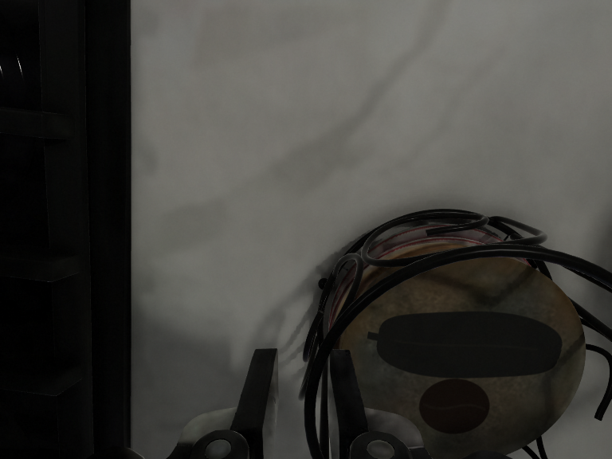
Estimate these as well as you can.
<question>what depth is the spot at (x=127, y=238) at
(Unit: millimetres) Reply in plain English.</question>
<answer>Approximately 188mm.</answer>
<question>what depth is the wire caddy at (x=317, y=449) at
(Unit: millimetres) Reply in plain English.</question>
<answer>Approximately 114mm.</answer>
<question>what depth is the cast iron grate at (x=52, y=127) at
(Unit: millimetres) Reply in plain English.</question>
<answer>Approximately 148mm.</answer>
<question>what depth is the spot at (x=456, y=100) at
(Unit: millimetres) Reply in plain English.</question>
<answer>Approximately 165mm.</answer>
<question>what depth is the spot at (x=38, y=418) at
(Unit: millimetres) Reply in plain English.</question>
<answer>Approximately 240mm.</answer>
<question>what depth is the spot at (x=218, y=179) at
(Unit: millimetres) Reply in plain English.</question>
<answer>Approximately 179mm.</answer>
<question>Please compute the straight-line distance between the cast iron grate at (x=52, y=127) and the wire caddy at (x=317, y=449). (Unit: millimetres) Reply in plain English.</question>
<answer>I get 154mm.</answer>
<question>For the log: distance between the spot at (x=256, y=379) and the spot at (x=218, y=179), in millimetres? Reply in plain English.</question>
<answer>Best guess: 106mm.</answer>
